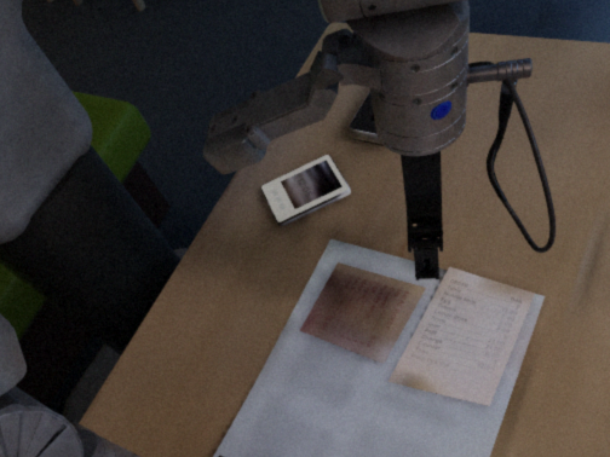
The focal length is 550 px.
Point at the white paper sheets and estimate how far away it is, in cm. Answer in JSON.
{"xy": [349, 441], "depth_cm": 46.4}
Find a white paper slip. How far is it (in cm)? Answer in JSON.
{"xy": [448, 342], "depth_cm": 48.0}
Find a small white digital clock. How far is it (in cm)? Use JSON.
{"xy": [320, 181], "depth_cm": 60.7}
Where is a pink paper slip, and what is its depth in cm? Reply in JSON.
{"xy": [350, 317], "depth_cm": 51.8}
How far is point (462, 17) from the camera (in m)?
0.278
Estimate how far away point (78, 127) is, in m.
0.553
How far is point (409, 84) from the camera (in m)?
0.298
